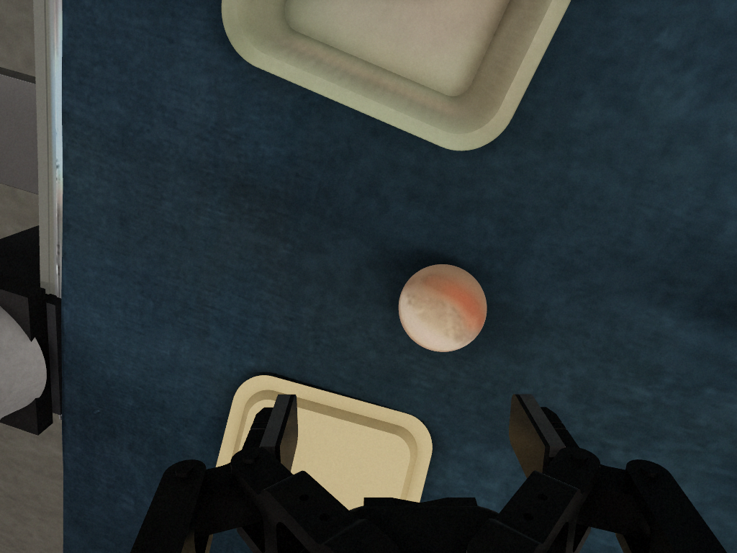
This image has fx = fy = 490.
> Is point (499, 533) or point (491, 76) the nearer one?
point (499, 533)
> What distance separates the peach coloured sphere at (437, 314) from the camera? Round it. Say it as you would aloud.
thirty-three centimetres
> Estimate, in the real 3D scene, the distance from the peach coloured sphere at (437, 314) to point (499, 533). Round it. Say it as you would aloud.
twenty-two centimetres
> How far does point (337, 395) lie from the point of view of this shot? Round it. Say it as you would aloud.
forty-four centimetres
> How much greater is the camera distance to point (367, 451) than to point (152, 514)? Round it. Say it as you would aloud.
thirty centimetres
